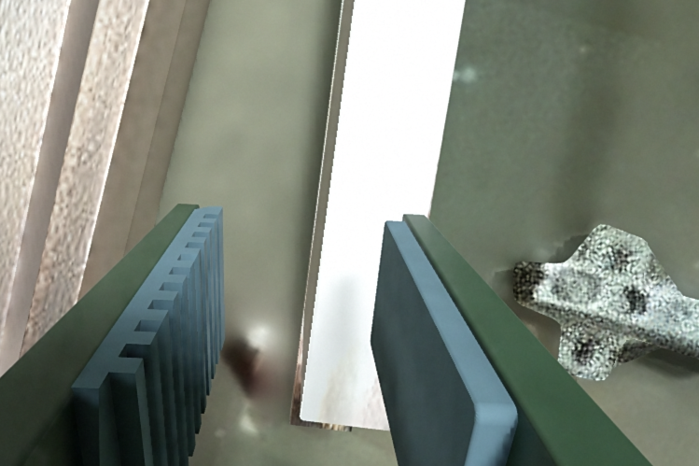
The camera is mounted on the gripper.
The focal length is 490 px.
**Question:** Tell me how to nudge the arm so it's aiming right at pixel (562, 319).
**Answer:** Approximately 76 mm to the right and 35 mm down.

**Question:** alignment move for pixel (42, 322)?
**Answer:** Jog 57 mm to the left and 20 mm down.

**Question:** Distance of pixel (568, 272) from the gripper fingertips?
**Answer:** 97 mm away.

